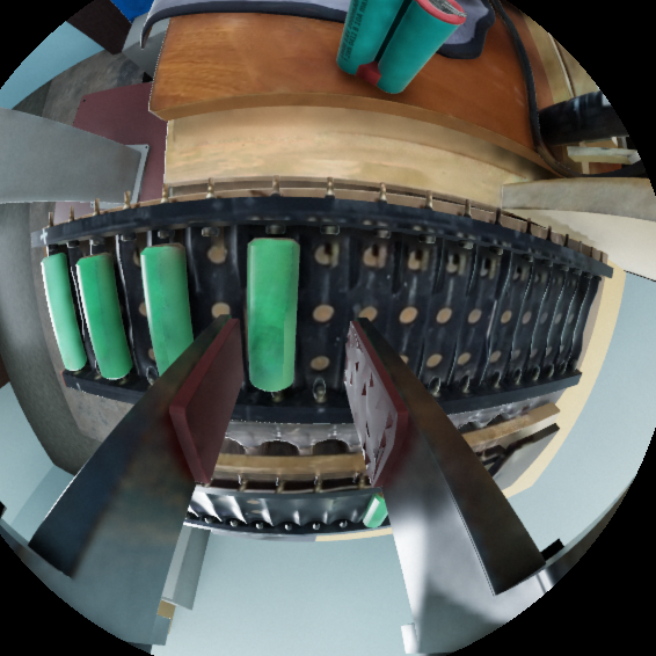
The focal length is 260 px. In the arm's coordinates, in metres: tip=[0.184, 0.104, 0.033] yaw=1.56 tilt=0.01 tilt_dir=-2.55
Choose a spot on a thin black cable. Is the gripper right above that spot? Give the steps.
Thin black cable: pixel (540, 147)
Going straight down, the gripper lands at: (294, 324)
Gap right in the image ≈ 0.157 m
Gap up in the image ≈ 0.115 m
Image right, in the arm's axes = (cos(yaw), sin(yaw)) = (cos(1.56), sin(1.56)) = (0.011, 1.000)
Image up, in the arm's axes = (-sin(yaw), cos(yaw)) = (-1.000, 0.011)
Move = gap right * image right + gap up * image up = 0.157 * (0.011, 1.000) + 0.115 * (-1.000, 0.011) = (-0.113, 0.158) m
Goal = tip + move = (0.184, 0.104) + (-0.113, 0.158) = (0.071, 0.262) m
Length of the move = sqrt((-0.113)^2 + 0.158^2) = 0.194 m
Lined up (within 0.02 m)? 0.194 >= 0.02, so no
